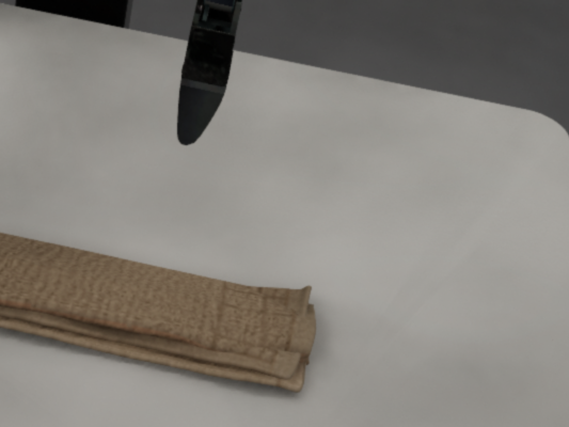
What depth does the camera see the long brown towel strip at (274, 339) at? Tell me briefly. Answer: Depth: 78.0 centimetres.
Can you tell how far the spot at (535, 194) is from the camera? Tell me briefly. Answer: Around 103.7 centimetres.
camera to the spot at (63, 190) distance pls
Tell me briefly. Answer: Close to 89.1 centimetres.
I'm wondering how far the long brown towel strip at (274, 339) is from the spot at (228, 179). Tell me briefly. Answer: Best guess: 21.1 centimetres.
